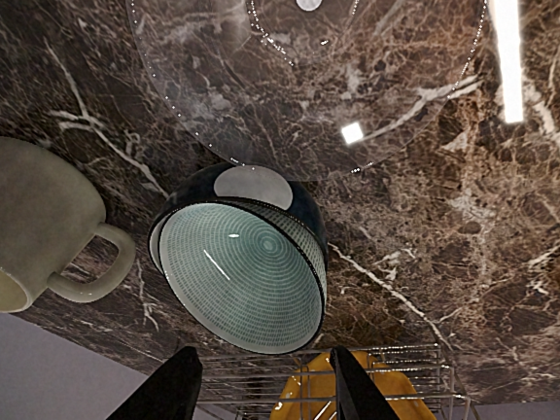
Question: what is distance of the light green bowl near x=262, y=250 to the camera
Reply in plain English.
Answer: Depth: 8.7 inches.

Question: Compute the depth of the spot at pixel x=1, y=90 in camera coordinates. Reply in plain English.
Answer: It's 7.5 inches away.

Question: Guess how far the metal wire dish rack near x=470, y=402 is from the lens. Reply in plain English.
Answer: I'd estimate 10.9 inches.

Question: The metal wire dish rack near x=470, y=402 from the light green bowl near x=262, y=250, distance? Reply in plain English.
Answer: It's about 10.2 inches.

Question: Distance from camera: which is greater, the spot at pixel x=314, y=228 or the spot at pixel x=229, y=226? Reply in plain English.
Answer: The spot at pixel x=229, y=226 is the more distant one.

Question: closer to camera: the spot at pixel x=92, y=337 or the spot at pixel x=533, y=241? Reply in plain English.
Answer: Should be the spot at pixel x=533, y=241.

Question: Looking at this photo, what's the depth of the spot at pixel x=263, y=277? Reply in plain English.
Answer: Its depth is about 8.8 inches.

Question: Work out how far the spot at pixel x=68, y=126 is from the camera's viewpoint. Reply in plain English.
Answer: Estimated at 8.1 inches.

